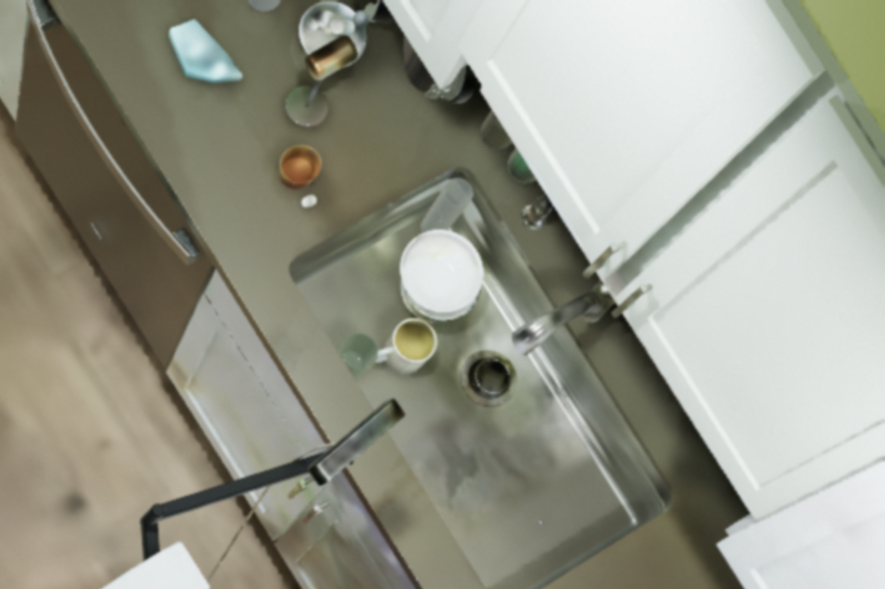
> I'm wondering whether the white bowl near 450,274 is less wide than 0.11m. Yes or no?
no
